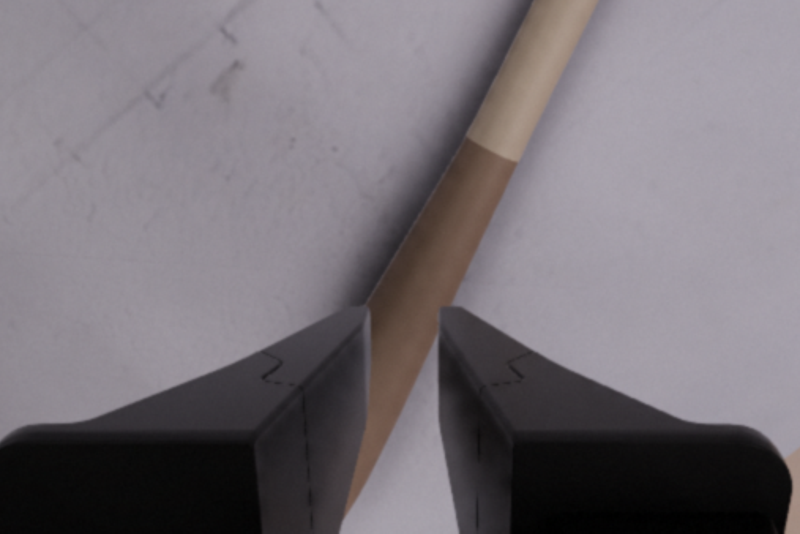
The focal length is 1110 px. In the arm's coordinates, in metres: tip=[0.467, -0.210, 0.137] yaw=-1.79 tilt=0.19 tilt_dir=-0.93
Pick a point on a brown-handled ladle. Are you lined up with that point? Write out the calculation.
Brown-handled ladle: at (505, 135)
Going straight down, the gripper lands at: (366, 171)
Offset right in the picture ≈ 0.032 m
Offset up in the picture ≈ 0.012 m
Picture right, in the arm's axes = (cos(yaw), sin(yaw)) = (cos(-1.79), sin(-1.79)) = (-0.217, -0.976)
Picture up, in the arm's axes = (-sin(yaw), cos(yaw)) = (0.976, -0.217)
Move = offset right * picture right + offset up * picture up = 0.032 * (-0.217, -0.976) + 0.012 * (0.976, -0.217) = (0.005, -0.034) m
Goal = tip + move = (0.467, -0.210) + (0.005, -0.034) = (0.472, -0.244) m
Length of the move = sqrt(0.005^2 + (-0.034)^2) = 0.034 m
Lined up (within 0.02 m)? 0.034 >= 0.02, so no
